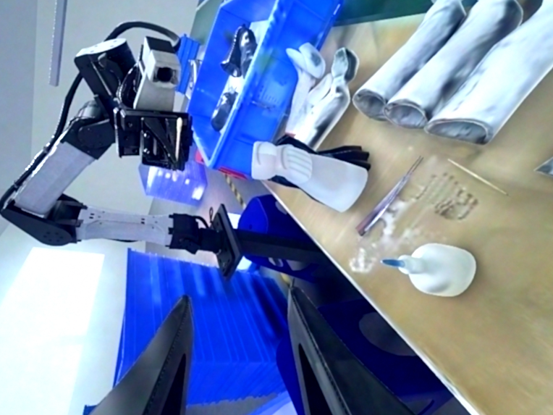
gripper has to go right for the white glue bottle at x=451, y=275?
Answer:
yes
gripper has to go right for the point at x=56, y=146?
Answer:
no
What is the distance that the fingertips are from the point at x=179, y=66? Roughly is fine.
Answer:
approx. 27cm
The white glue bottle at x=451, y=275 — how far ahead of the fingertips along the approach axis? Roughly is fine.
Answer:
approx. 7cm
How far to go forward till I'm level with the point at x=56, y=146? Roughly is fine.
Answer:
approx. 32cm
